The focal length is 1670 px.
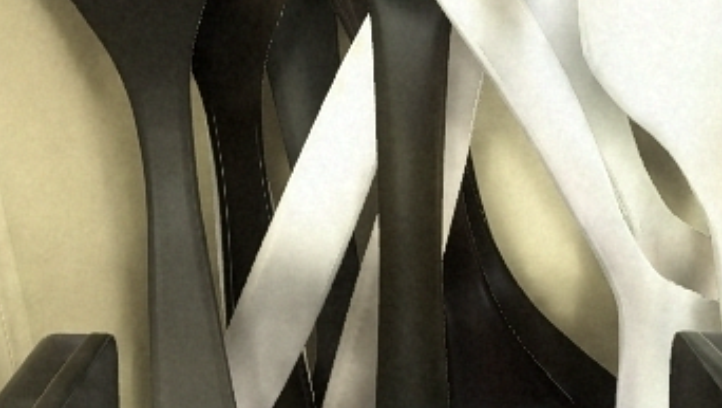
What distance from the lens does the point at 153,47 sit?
8.25 inches

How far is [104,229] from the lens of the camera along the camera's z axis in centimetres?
22.2

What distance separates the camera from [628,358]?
0.215 meters

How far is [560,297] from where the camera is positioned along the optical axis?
0.803 feet

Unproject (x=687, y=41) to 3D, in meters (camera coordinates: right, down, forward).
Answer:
(0.043, -0.021, 0.217)

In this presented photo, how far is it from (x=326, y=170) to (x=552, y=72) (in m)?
0.033

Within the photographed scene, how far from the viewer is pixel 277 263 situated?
22.5cm

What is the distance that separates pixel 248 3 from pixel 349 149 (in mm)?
23

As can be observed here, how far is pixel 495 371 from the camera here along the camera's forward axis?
0.225 meters

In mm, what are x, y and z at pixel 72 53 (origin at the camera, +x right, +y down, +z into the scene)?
(-38, -20, 219)

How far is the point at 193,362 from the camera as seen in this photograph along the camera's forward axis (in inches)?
8.61

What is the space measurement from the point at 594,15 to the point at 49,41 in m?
0.071

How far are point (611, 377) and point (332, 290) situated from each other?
4.0 centimetres

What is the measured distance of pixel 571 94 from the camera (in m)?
0.209

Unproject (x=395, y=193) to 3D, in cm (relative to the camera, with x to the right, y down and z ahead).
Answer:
(0.4, -0.1, 21.1)

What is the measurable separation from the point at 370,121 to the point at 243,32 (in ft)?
0.066

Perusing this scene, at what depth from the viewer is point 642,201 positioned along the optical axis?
230mm

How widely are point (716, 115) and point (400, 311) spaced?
0.049 m
